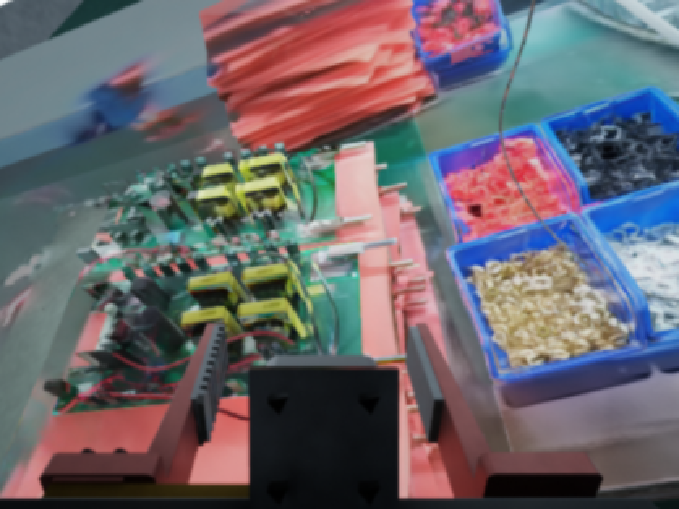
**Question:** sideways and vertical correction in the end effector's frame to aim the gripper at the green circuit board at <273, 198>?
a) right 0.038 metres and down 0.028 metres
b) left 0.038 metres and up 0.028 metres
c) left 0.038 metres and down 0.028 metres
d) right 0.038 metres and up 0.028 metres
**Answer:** c)

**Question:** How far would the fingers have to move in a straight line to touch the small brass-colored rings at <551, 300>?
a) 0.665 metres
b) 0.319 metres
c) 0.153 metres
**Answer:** b)

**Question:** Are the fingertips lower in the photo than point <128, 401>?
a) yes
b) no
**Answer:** b)

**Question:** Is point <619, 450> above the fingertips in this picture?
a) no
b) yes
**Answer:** a)

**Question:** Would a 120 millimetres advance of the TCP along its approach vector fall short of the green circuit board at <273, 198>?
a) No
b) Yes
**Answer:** b)

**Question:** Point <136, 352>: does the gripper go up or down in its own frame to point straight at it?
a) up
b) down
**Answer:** b)

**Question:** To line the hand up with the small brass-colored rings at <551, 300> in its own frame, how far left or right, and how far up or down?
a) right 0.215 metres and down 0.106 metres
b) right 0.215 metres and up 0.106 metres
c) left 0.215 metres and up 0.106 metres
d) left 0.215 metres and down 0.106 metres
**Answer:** a)

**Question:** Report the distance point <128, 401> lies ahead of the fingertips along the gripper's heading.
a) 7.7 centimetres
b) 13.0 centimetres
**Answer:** b)

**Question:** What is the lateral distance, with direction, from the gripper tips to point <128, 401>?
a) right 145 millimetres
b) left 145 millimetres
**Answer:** b)

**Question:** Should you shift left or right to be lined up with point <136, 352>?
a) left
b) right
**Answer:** a)

